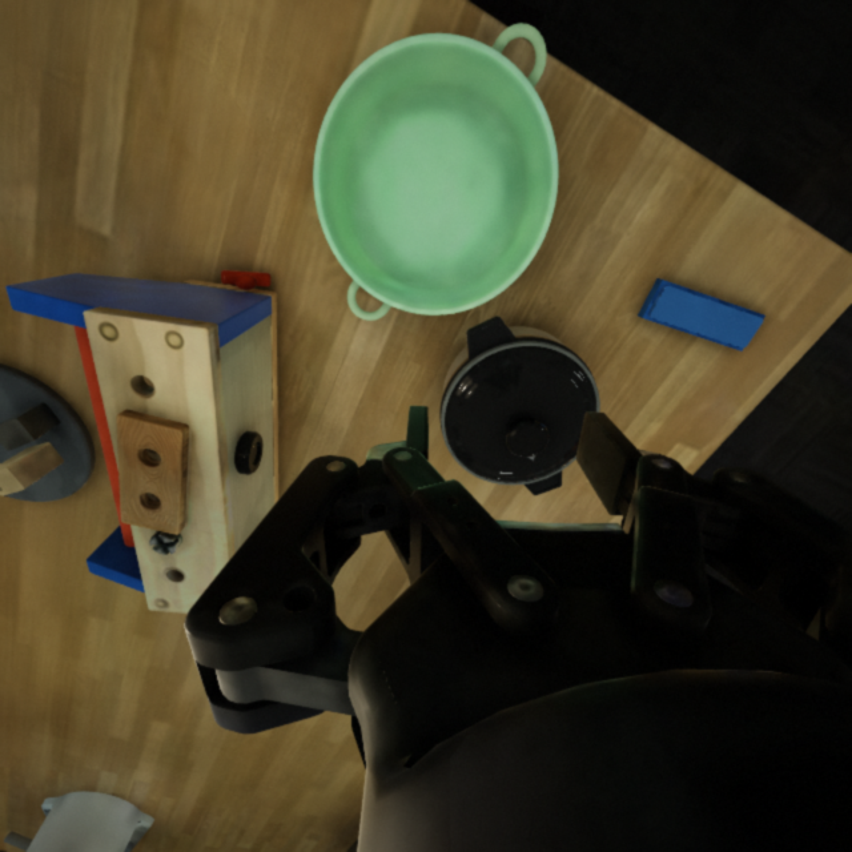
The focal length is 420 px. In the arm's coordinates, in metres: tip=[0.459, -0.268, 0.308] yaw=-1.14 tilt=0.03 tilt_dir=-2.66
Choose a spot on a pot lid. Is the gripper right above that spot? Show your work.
Pot lid: pixel (517, 398)
Spot straight below the gripper: (464, 314)
Gap right in the picture ≈ 0.038 m
Gap up in the picture ≈ -0.045 m
Picture right, in the arm's axes = (cos(yaw), sin(yaw)) = (cos(-1.14), sin(-1.14)) = (0.418, -0.909)
Picture up, in the arm's axes = (-sin(yaw), cos(yaw)) = (0.909, 0.418)
Move = gap right * picture right + gap up * picture up = 0.038 * (0.418, -0.909) + (-0.045) * (0.909, 0.418) = (-0.025, -0.053) m
Target = tip + move = (0.459, -0.268) + (-0.025, -0.053) = (0.434, -0.321) m
Length of the move = sqrt((-0.025)^2 + (-0.053)^2) = 0.059 m
Lined up (within 0.02 m)? 0.059 >= 0.02, so no
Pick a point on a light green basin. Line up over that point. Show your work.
Light green basin: pixel (390, 159)
Spot straight below the gripper: (464, 314)
Gap right in the picture ≈ -0.062 m
Gap up in the picture ≈ 0.110 m
Picture right, in the arm's axes = (cos(yaw), sin(yaw)) = (cos(-1.14), sin(-1.14)) = (0.418, -0.909)
Picture up, in the arm's axes = (-sin(yaw), cos(yaw)) = (0.909, 0.418)
Move = gap right * picture right + gap up * picture up = -0.062 * (0.418, -0.909) + 0.110 * (0.909, 0.418) = (0.074, 0.102) m
Target = tip + move = (0.459, -0.268) + (0.074, 0.102) = (0.533, -0.166) m
Length of the move = sqrt(0.074^2 + 0.102^2) = 0.126 m
Lined up before moving (within 0.02 m)? 0.126 >= 0.02, so no
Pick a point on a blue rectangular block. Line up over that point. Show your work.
Blue rectangular block: pixel (719, 324)
Spot straight below the gripper: (464, 314)
Gap right in the picture ≈ 0.207 m
Gap up in the picture ≈ 0.003 m
Picture right, in the arm's axes = (cos(yaw), sin(yaw)) = (cos(-1.14), sin(-1.14)) = (0.418, -0.909)
Picture up, in the arm's axes = (-sin(yaw), cos(yaw)) = (0.909, 0.418)
Move = gap right * picture right + gap up * picture up = 0.207 * (0.418, -0.909) + 0.003 * (0.909, 0.418) = (0.089, -0.187) m
Target = tip + move = (0.459, -0.268) + (0.089, -0.187) = (0.548, -0.455) m
Length of the move = sqrt(0.089^2 + (-0.187)^2) = 0.207 m
Lined up before moving (within 0.02 m)? 0.207 >= 0.02, so no
